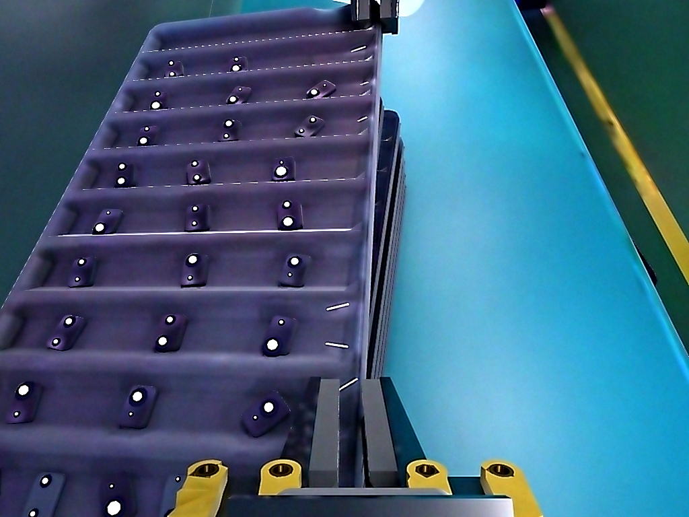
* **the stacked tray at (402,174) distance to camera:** 0.431 meters
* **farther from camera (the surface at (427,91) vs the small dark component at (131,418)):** the surface at (427,91)
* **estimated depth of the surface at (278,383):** 0.207 meters
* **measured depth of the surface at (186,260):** 0.253 meters
